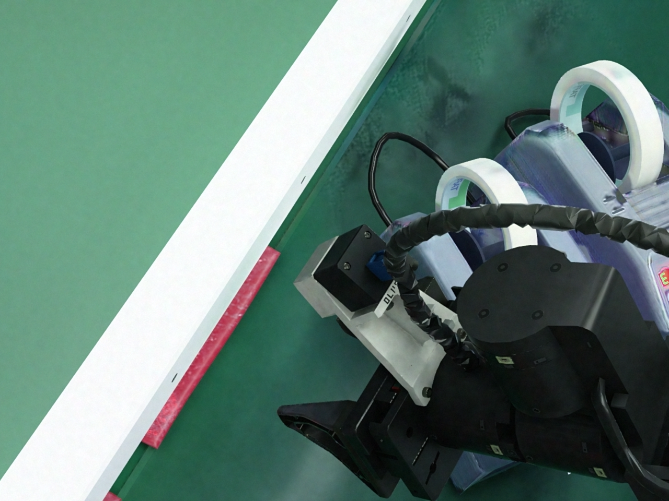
closest to lens, the spot at pixel 16,225 or the white tape roll at 644,173: The spot at pixel 16,225
the black power cable at 440,160 observed depth: 104.7cm
d(the spot at pixel 388,115, the white tape roll at 644,173): 24.1cm
the spot at pixel 220,389 distance to camera: 94.6cm
